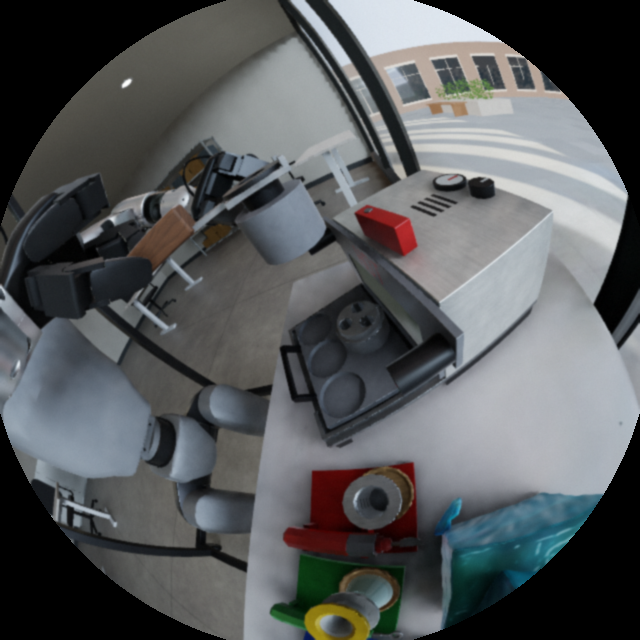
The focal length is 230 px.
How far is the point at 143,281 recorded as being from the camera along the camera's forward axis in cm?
11.1

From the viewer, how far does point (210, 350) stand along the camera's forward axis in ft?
6.197

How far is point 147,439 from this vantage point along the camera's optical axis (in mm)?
262

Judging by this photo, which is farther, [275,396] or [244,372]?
[244,372]

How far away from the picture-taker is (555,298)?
5.93 inches

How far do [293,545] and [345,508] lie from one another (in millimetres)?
65

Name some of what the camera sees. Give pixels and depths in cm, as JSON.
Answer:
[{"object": "dark grey flanged cylinder", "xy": [268, 224], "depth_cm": 11.1}, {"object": "silver metal box", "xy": [397, 242], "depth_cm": 12.2}, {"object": "rack", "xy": [336, 351], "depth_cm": 22.6}]

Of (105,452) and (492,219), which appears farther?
(105,452)

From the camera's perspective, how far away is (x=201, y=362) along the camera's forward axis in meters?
1.851

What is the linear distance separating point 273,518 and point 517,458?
0.226 m

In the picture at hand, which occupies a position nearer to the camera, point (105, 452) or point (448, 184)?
point (448, 184)

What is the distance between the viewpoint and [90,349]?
202 millimetres

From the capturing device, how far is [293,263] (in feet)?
6.804

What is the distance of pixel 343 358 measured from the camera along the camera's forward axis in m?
0.217

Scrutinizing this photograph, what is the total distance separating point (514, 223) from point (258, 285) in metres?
2.197

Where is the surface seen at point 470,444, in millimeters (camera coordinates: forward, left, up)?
(136, -119, -98)

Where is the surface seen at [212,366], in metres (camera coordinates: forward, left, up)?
(1.721, 0.884, -0.382)

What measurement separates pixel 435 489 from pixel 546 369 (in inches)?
5.52
